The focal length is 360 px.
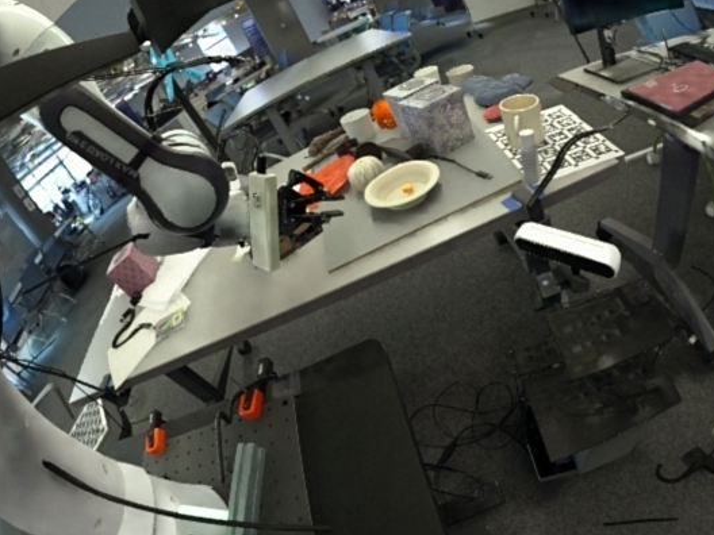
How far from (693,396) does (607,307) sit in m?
0.742

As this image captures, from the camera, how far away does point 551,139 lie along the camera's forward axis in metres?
0.664

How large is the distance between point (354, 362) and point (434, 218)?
12.58 inches

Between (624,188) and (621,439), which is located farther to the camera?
(624,188)

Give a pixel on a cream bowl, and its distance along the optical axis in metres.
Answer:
[384, 187], 0.759 metres

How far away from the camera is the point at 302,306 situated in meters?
0.654

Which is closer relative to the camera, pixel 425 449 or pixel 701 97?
pixel 701 97

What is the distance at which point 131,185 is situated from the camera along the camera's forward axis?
33.0 cm

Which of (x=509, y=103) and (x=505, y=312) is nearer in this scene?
(x=509, y=103)

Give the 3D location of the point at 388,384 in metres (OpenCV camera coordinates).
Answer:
(0.035, 0.133, 0.399)

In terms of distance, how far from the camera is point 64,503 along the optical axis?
0.182m

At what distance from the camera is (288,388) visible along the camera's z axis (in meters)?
0.453

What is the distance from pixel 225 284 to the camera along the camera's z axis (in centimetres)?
82.2

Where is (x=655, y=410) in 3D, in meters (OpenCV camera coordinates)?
(0.556, 0.280, 0.489)

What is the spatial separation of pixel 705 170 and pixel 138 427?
11.091ft

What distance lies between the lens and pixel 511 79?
899 millimetres

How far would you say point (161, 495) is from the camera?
0.924ft

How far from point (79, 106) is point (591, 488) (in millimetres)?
1299

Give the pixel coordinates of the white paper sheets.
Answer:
(161, 288)
